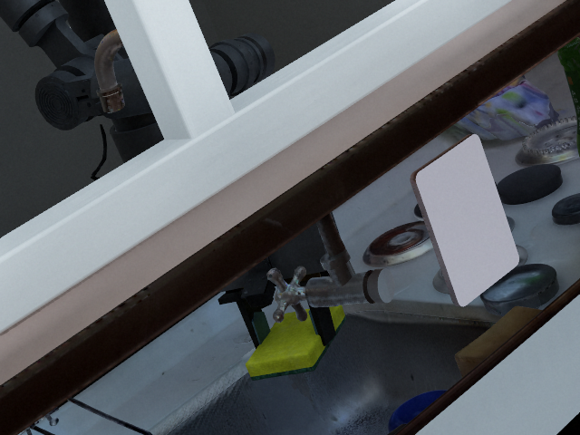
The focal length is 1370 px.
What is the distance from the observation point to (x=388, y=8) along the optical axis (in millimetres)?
1030

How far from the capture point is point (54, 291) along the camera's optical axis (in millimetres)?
822

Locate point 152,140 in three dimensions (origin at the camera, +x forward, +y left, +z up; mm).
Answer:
(2008, 201, 114)

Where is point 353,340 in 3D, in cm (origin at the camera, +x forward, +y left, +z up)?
(161.8, -7.5, -14.5)

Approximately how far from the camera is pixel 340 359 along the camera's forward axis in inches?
64.03

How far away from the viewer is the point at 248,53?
138.5cm

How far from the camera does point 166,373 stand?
1.606m

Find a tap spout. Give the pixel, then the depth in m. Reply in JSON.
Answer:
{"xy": [107, 53], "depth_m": 1.128}

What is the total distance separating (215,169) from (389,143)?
232 millimetres

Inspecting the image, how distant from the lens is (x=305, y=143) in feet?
3.044

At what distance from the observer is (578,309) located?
1.224 m

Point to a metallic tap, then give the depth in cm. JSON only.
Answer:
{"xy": [343, 288], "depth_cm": 108.1}

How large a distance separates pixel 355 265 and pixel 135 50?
84.7cm

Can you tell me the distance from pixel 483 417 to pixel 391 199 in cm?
71.8

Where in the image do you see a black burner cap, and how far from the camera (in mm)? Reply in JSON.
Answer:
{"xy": [521, 182], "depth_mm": 1689}

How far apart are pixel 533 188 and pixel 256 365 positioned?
0.464 meters

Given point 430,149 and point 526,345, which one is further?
point 430,149

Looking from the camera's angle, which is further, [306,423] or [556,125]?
[556,125]

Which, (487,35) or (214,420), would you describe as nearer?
(487,35)

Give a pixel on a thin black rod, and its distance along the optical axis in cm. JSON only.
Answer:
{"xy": [130, 426], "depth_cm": 133.5}

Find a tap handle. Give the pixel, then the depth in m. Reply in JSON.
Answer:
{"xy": [291, 297], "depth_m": 1.115}

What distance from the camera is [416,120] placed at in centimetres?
110.7
